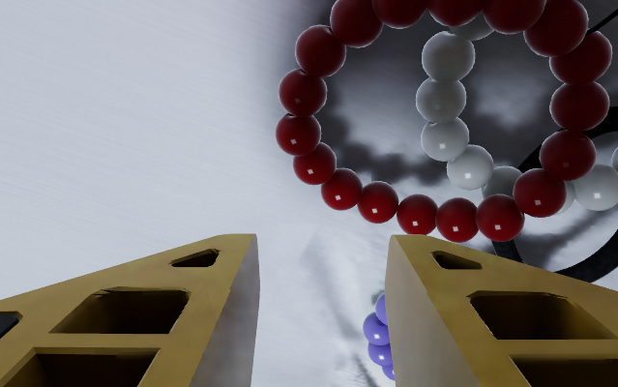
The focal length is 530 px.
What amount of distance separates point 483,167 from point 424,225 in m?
0.018

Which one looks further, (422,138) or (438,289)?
(422,138)

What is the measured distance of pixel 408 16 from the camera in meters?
0.091

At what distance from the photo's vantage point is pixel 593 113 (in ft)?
0.319

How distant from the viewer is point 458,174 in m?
0.116

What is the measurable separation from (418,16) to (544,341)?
6.2cm

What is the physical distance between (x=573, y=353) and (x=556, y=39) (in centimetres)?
5.9

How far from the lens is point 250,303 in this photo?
0.077 metres

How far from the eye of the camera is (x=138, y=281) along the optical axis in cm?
6.1

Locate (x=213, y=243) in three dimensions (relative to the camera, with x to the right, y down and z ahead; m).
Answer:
(-0.013, 0.007, 0.074)

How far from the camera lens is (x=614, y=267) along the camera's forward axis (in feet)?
0.411

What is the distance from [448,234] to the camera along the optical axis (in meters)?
0.117

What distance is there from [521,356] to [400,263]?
0.027 meters

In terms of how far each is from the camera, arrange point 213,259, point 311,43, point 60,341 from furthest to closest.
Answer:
point 311,43 → point 213,259 → point 60,341

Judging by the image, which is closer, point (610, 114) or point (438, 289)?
point (438, 289)

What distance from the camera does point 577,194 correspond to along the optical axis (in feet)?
0.376

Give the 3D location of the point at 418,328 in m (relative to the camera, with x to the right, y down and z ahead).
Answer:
(0.013, 0.016, 0.064)
